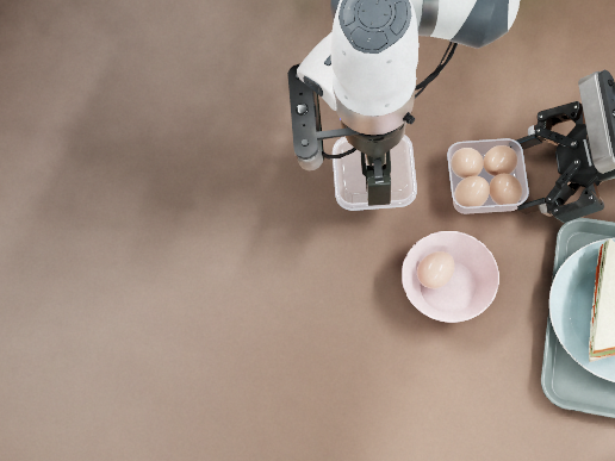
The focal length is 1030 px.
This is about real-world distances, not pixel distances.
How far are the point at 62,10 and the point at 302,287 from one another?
1.865 feet

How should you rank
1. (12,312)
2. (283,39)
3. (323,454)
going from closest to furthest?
(323,454) < (12,312) < (283,39)

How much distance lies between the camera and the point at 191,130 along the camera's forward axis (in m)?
1.428

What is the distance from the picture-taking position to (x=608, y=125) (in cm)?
119.2

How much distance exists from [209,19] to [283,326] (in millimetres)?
478

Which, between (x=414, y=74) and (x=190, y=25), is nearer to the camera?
(x=414, y=74)

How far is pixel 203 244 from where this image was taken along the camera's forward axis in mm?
1366

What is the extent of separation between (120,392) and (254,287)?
0.712ft

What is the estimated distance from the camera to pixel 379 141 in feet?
3.770

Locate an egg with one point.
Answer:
(432, 266)

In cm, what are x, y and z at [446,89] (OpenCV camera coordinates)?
(19.1, -19.4, 142.7)

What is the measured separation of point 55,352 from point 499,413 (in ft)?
1.859

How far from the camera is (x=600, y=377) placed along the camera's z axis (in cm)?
124.4

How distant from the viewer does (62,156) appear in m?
1.426

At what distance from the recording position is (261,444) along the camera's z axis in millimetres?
1268

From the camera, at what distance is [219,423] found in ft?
4.200

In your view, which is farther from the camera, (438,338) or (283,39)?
(283,39)

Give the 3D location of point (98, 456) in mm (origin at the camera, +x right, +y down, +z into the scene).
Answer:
(-260, 282, 1274)
